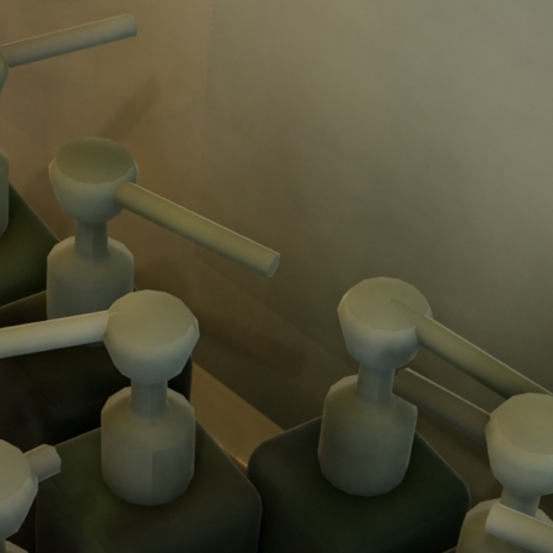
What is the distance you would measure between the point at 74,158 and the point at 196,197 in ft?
0.410

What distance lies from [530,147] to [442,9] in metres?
0.043

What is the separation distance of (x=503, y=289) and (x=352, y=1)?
9.0 centimetres

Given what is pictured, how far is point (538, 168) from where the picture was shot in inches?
20.37

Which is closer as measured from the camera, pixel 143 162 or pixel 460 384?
pixel 460 384

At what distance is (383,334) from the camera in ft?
1.554

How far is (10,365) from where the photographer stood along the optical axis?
541 mm

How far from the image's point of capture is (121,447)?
0.486 metres

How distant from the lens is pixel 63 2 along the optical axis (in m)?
0.637

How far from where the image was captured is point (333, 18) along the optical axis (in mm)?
548

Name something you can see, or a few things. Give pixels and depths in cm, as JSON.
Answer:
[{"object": "pump bottle", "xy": [504, 517], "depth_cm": 43.6}]

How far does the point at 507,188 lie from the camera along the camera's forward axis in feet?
1.736

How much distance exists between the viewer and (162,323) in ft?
1.531

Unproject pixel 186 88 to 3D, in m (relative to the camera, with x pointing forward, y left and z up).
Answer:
(0.611, 0.028, 0.058)

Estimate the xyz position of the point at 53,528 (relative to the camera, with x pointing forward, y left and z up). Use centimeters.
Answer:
(51.4, 5.8, -6.6)

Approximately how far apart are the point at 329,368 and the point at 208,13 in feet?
0.391

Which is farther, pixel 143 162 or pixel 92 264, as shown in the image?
pixel 143 162

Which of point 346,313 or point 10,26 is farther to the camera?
point 10,26
